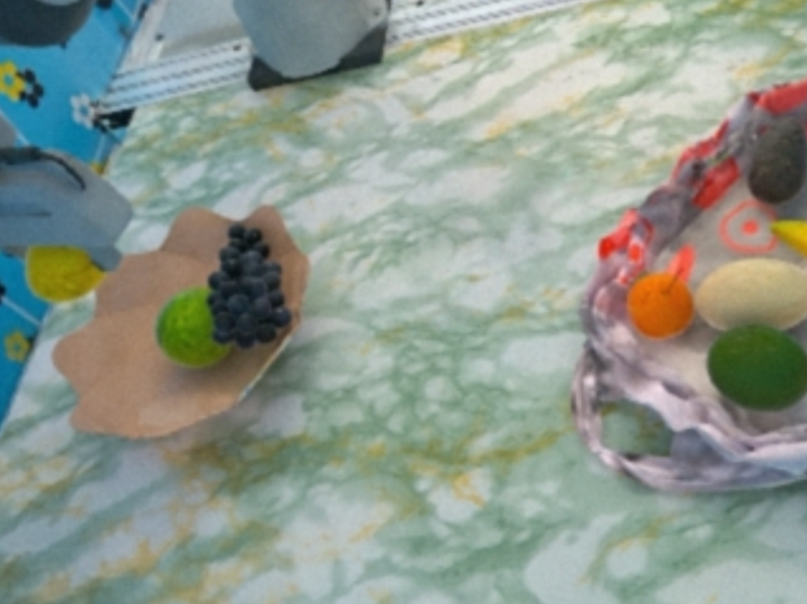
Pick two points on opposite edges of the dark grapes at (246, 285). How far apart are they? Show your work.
Actual size ≈ 6.2 cm
Opposite edges: (210, 291), (281, 281)
Size in the image = √((281 − 210)² + (291 − 281)²) = 72 px
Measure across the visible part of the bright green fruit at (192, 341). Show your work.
Actual size ≈ 7.0 cm
Opposite edges: (175, 295), (202, 367)
Size in the image = √((202 − 175)² + (367 − 295)²) = 77 px
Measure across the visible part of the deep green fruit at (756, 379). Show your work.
Actual size ≈ 6.3 cm
Opposite edges: (749, 410), (770, 325)
Size in the image = √((770 − 749)² + (410 − 325)²) = 88 px
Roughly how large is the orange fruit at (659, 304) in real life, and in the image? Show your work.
Actual size ≈ 5.1 cm
Opposite edges: (659, 274), (659, 340)
Size in the image = 340 − 274 = 66 px
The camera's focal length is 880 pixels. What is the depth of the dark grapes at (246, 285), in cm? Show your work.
Depth = focal length × actual size ÷ size in the image = 880 × 6.2 ÷ 72 = 75.8 cm
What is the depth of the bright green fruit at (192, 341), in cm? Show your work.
Depth = focal length × actual size ÷ size in the image = 880 × 7.0 ÷ 77 = 80.0 cm
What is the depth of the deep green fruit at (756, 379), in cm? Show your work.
Depth = focal length × actual size ÷ size in the image = 880 × 6.3 ÷ 88 = 63.0 cm
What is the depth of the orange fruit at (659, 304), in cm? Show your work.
Depth = focal length × actual size ÷ size in the image = 880 × 5.1 ÷ 66 = 68.0 cm
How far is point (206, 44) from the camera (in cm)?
118.5
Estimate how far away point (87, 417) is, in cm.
74.7
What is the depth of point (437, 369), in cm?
75.2
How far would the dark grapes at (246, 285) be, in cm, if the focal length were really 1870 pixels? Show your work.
Depth = focal length × actual size ÷ size in the image = 1870 × 6.2 ÷ 72 = 161.0 cm
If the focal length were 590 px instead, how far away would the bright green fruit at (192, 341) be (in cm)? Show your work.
Depth = focal length × actual size ÷ size in the image = 590 × 7.0 ÷ 77 = 53.6 cm
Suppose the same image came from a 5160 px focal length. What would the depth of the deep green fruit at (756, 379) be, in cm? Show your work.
Depth = focal length × actual size ÷ size in the image = 5160 × 6.3 ÷ 88 = 369.4 cm
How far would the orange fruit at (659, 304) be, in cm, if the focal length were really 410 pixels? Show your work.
Depth = focal length × actual size ÷ size in the image = 410 × 5.1 ÷ 66 = 31.7 cm
